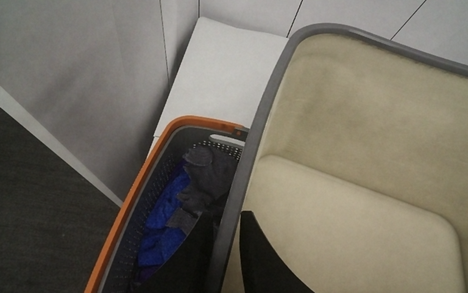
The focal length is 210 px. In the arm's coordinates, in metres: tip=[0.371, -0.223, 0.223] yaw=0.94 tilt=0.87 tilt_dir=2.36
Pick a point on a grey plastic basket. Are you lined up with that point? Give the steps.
Grey plastic basket: at (172, 142)
Where the gripper would land, going straight down: (201, 251)
Error right in the picture: about -0.070 m
Error up in the picture: about 0.186 m
Picture right, in the arm's axes = (cos(yaw), sin(yaw)) = (cos(0.94), sin(0.94)) = (0.590, 0.808)
Picture up, in the arm's axes = (-sin(yaw), cos(yaw)) = (-0.808, 0.590)
Move = error right * picture right + error up * picture up = -0.070 * (0.590, 0.808) + 0.186 * (-0.808, 0.590) = (-0.192, 0.053) m
Goal = tip + move = (0.371, -0.223) + (-0.192, 0.053) = (0.179, -0.170) m
Length of the move = sqrt((-0.192)^2 + 0.053^2) = 0.199 m
Lined up (within 0.02 m)? 0.199 >= 0.02, so no
